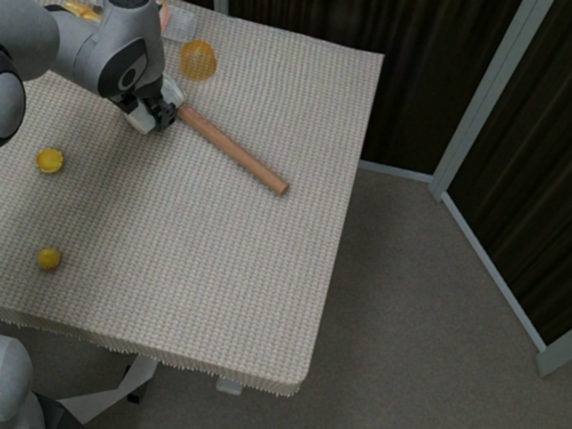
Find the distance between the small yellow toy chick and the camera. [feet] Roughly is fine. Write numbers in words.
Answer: four feet
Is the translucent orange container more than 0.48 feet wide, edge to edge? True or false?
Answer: false
